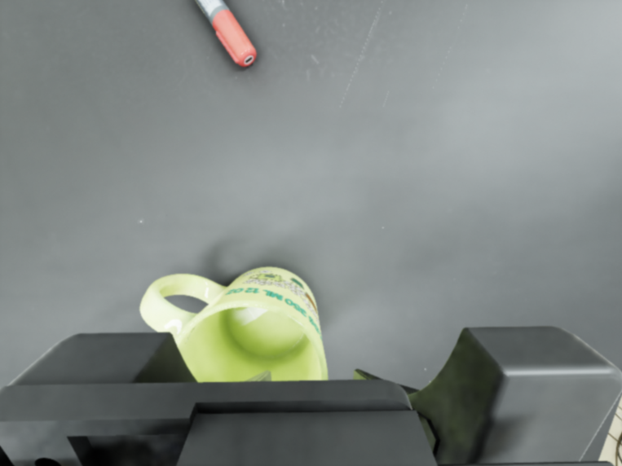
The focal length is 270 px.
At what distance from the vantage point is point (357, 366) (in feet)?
0.78

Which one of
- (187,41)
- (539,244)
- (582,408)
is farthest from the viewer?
(539,244)

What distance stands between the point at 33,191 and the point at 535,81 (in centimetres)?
43.1

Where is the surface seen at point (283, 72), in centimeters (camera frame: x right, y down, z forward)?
(-2.3, -13.3, 22.0)

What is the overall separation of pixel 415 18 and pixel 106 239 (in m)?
0.32

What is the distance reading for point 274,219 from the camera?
228 millimetres

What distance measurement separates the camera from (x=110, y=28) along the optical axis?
8.41 inches

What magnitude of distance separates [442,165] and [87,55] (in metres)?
0.31

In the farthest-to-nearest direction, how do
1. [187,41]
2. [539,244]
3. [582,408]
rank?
[539,244]
[187,41]
[582,408]

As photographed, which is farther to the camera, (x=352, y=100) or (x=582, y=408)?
(x=352, y=100)

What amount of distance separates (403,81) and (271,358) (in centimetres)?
25.9

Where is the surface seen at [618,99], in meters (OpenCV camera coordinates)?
(0.265, -0.115, 0.230)

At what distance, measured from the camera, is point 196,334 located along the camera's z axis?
0.17 meters

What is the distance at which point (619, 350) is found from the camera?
24.5cm

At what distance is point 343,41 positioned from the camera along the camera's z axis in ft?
0.72

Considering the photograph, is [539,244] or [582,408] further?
[539,244]

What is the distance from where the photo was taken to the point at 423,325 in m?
0.24

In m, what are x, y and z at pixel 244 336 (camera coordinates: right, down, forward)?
(-0.057, 0.088, 0.225)

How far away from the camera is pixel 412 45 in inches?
8.72

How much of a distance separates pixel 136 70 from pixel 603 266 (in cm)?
43.7

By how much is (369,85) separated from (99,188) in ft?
0.79

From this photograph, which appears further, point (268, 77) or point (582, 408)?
point (268, 77)

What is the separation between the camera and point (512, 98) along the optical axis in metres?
0.23
